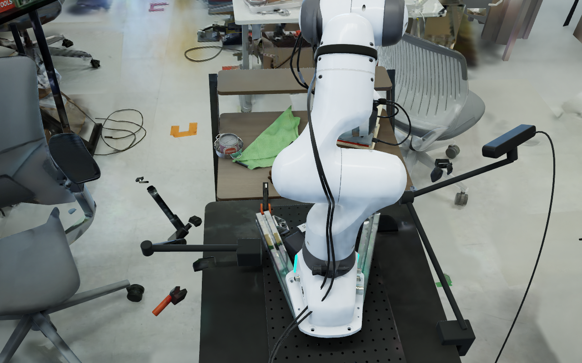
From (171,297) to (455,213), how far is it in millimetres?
1621

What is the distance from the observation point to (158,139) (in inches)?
109.26

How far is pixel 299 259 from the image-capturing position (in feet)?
3.569

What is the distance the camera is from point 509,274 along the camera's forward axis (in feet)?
7.147

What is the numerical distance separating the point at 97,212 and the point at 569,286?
2214 millimetres

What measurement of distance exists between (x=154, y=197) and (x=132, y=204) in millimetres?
1278

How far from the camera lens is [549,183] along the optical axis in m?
2.600

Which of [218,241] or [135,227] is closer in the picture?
[218,241]

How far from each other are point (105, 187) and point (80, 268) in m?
0.505

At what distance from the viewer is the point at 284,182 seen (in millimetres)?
888

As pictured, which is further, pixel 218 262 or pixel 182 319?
pixel 182 319

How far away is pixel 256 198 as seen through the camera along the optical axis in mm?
1513

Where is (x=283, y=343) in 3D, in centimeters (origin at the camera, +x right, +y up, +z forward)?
(-1.7, -36.9, 110.2)

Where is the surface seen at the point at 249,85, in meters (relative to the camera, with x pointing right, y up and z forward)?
(-0.147, 0.344, 1.730)

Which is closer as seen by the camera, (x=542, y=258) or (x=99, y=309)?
(x=99, y=309)

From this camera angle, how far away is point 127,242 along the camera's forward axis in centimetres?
225.0

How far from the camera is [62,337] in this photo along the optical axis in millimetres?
1914
